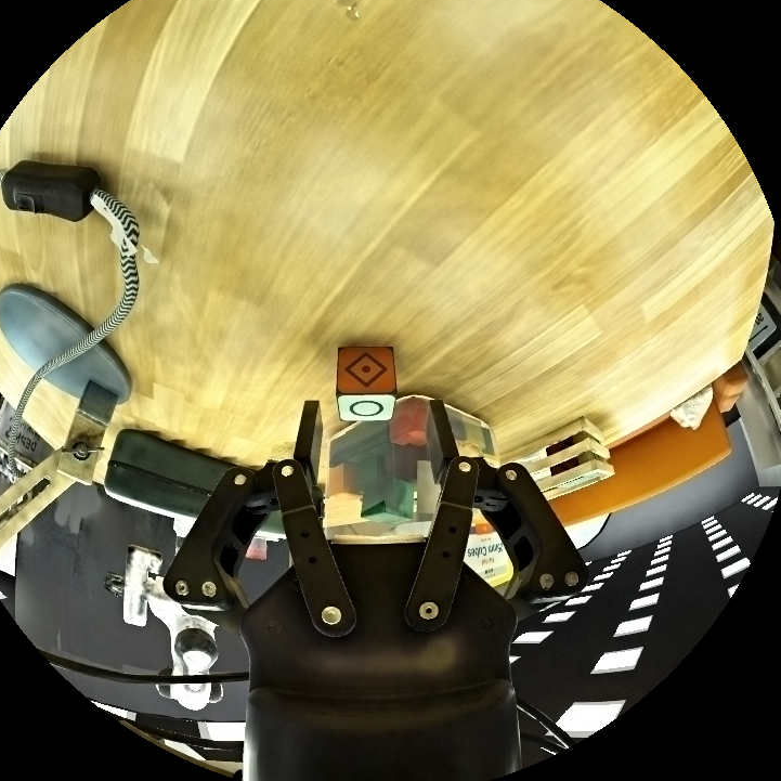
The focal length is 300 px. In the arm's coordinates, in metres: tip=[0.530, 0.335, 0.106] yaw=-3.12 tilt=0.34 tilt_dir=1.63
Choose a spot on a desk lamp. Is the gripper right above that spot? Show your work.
Desk lamp: pixel (101, 387)
Where the gripper would land: (372, 363)
Offset right in the picture ≈ -0.214 m
Offset up in the picture ≈ -0.012 m
Picture right, in the arm's axes = (cos(yaw), sin(yaw)) = (cos(-3.12), sin(-3.12)) = (-1.000, -0.022)
Picture up, in the arm's axes = (-sin(yaw), cos(yaw)) = (0.022, -1.000)
Move = offset right · picture right + offset up · picture up = -0.214 · (-1.000, -0.022) + (-0.012) · (0.022, -1.000) = (0.214, 0.017) m
Target = tip + move = (0.530, 0.335) + (0.214, 0.017) = (0.744, 0.352) m
Length of the move = √(0.214² + 0.017²) = 0.215 m
Lined up (within 0.02 m)? 0.215 ≥ 0.02, so no
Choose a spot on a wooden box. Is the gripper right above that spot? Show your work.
Wooden box: pixel (584, 450)
Where the gripper would land: (372, 363)
Offset right in the picture ≈ 0.213 m
Offset up in the picture ≈ -0.101 m
Picture right, in the arm's axes = (cos(yaw), sin(yaw)) = (cos(-3.12), sin(-3.12)) = (-1.000, -0.022)
Picture up, in the arm's axes = (-sin(yaw), cos(yaw)) = (0.022, -1.000)
Move = offset right · picture right + offset up · picture up = 0.213 · (-1.000, -0.022) + (-0.101) · (0.022, -1.000) = (-0.215, 0.096) m
Target = tip + move = (0.530, 0.335) + (-0.215, 0.096) = (0.315, 0.431) m
Length of the move = √((-0.215)² + 0.096²) = 0.235 m
Lined up (within 0.02 m)? 0.235 ≥ 0.02, so no
